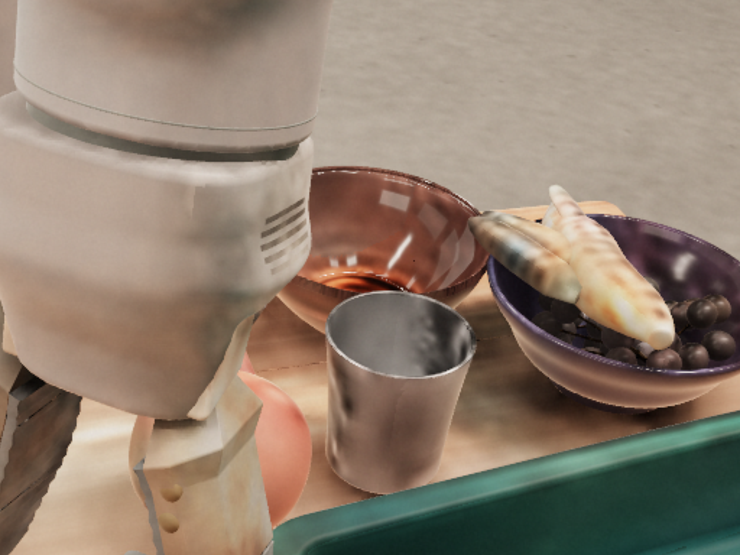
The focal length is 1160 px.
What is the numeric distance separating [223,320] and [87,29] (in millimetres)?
83

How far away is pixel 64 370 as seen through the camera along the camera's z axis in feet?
1.090

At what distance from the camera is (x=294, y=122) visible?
1.029ft

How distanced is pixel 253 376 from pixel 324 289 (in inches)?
4.19

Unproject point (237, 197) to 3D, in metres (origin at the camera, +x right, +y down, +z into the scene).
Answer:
(-0.034, -0.020, 0.303)

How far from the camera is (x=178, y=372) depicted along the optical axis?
32.3 centimetres

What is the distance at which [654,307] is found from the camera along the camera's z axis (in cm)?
58.0

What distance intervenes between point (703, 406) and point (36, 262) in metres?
0.462

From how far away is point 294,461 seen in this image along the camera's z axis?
50.7 centimetres

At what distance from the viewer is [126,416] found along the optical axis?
1.989ft

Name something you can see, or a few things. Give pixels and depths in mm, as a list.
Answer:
- half peeled toy banana (558, 253): 628 mm
- metal cup (395, 392): 534 mm

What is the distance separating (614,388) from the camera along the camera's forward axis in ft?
1.991

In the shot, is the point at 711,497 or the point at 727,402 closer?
the point at 711,497

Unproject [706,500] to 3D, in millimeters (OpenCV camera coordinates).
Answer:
(159, 106, 543)

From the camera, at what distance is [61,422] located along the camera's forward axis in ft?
1.282

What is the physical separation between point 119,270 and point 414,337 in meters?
0.307
